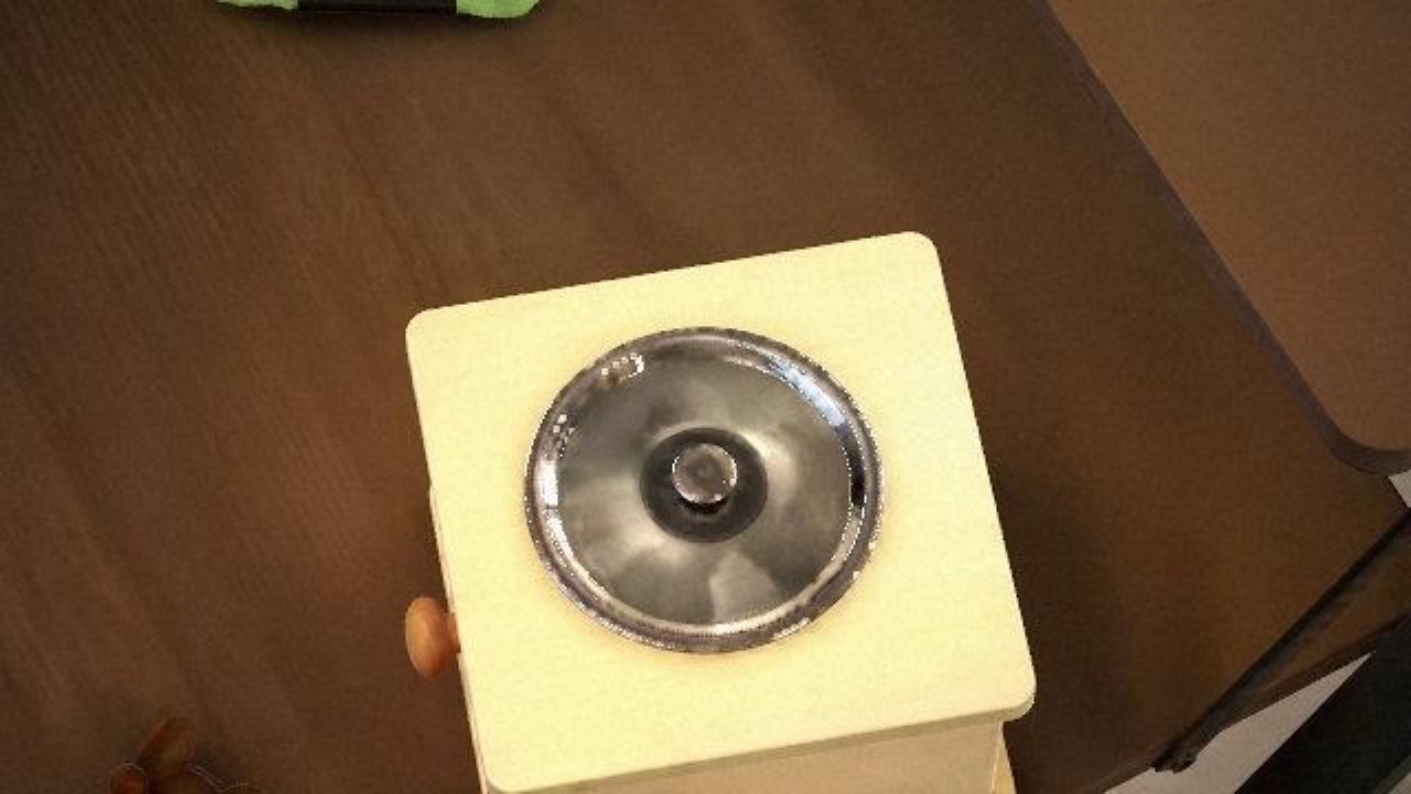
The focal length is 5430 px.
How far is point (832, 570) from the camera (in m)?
1.474
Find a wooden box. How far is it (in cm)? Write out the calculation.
Pixel: (847, 709)
Edge pixels: (414, 601), (996, 506)
Size in the image = √((996 − 414)² + (601 − 506)²) = 590 px
Physical size ≈ 16.9 cm
Depth = focal length × physical size / size in the image = 5430 × 16.9 / 590 = 155.5 cm
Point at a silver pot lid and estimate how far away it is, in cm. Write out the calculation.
Pixel: (677, 532)
Edge pixels: (523, 490), (884, 490)
Size in the image = 884 − 523 = 361 px
Physical size ≈ 9.9 cm
Depth = focal length × physical size / size in the image = 5430 × 9.9 / 361 = 148.9 cm
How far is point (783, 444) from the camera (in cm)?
149.1
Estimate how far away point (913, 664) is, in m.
1.464
